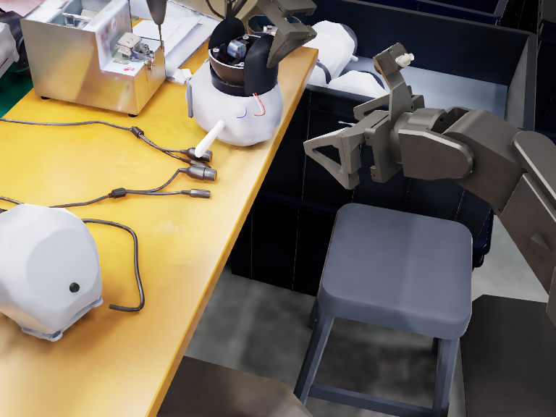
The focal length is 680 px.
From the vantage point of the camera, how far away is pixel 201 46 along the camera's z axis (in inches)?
50.72

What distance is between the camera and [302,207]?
160.3 cm

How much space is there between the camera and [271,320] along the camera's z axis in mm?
1758

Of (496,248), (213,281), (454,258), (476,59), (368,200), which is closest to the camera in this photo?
(213,281)

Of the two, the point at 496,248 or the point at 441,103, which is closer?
the point at 441,103

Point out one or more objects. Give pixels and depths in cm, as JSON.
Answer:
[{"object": "stool", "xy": [433, 297], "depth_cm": 124.0}, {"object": "dark cable", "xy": [195, 173], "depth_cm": 97.4}, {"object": "silver screw feeder", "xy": [64, 40], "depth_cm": 103.2}]

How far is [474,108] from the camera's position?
162.2cm

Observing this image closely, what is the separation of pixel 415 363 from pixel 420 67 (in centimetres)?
75.2

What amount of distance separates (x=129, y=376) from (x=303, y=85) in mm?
667

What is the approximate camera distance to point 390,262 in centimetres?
130.1

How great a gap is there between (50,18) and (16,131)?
0.181m

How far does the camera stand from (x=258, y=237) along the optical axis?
68.33 inches

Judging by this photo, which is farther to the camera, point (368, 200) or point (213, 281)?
point (368, 200)

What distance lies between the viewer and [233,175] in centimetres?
99.9

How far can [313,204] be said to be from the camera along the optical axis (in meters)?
1.605

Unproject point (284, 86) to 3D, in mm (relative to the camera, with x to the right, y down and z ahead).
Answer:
(12, -215, 1196)

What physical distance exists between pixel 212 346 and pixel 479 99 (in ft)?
2.929

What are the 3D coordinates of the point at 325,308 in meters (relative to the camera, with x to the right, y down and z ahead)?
(0.088, 0.186, 1.258)
